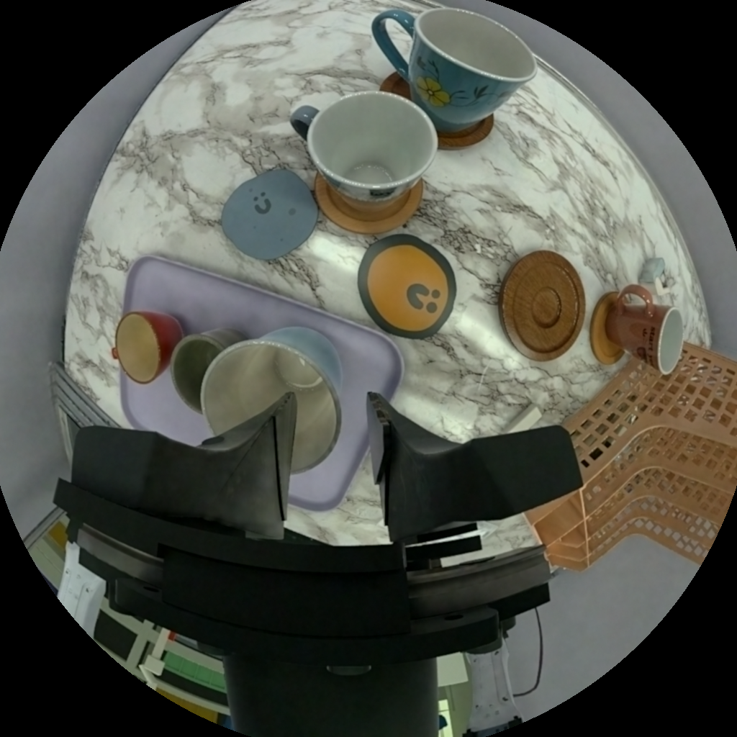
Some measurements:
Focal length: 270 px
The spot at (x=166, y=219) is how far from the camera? 186 millimetres.
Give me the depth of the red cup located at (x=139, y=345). 197 millimetres.
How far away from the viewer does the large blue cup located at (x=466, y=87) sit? 88 millimetres.
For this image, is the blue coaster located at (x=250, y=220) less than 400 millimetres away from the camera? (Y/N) Y.
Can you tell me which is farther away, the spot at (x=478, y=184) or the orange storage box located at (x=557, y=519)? The orange storage box located at (x=557, y=519).
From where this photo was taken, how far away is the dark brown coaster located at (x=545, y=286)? 209 millimetres.
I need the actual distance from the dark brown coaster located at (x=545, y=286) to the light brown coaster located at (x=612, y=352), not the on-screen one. 146 millimetres.
